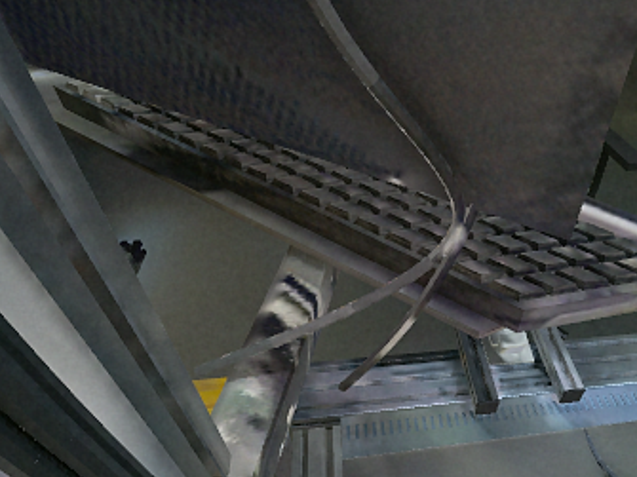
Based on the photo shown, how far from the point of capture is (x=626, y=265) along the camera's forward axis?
20.7cm

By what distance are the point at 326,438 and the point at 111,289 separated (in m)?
0.52

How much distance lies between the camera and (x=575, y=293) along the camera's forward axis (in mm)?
202

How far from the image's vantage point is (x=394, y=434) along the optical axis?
0.56 meters

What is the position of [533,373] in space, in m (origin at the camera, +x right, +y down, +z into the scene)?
(0.317, 0.198, 0.584)

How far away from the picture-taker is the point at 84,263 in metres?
0.12

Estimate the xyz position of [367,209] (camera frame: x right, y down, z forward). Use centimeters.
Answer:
(3.4, -1.5, 26.5)

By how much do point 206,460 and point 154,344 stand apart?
7.4cm

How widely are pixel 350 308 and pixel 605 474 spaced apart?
1.690 feet

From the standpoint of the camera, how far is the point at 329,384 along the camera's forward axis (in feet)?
2.05

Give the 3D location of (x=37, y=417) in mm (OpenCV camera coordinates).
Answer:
(-41, 29, 83)

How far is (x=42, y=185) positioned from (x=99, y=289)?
29 mm

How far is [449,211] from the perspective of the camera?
25.6 cm

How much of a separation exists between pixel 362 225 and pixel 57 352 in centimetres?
17.3

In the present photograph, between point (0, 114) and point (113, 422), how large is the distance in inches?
2.84

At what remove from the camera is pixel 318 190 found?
0.28 metres

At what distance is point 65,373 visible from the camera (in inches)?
4.46

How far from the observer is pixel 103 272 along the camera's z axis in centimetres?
12.1
